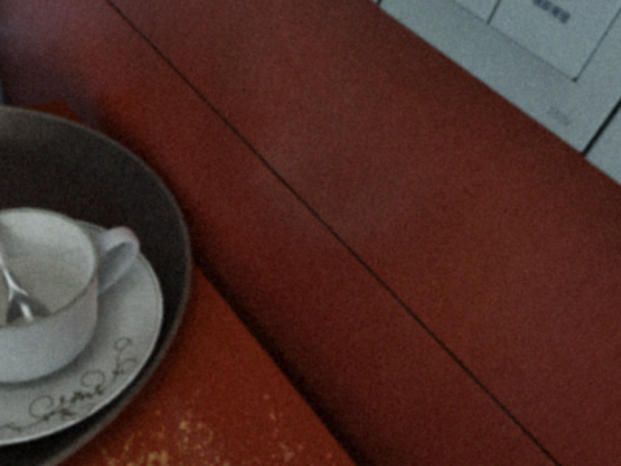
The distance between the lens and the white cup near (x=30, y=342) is 27.3 cm.
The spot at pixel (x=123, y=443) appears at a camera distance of 30.7 cm.
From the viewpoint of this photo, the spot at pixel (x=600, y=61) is 14.2 cm away.
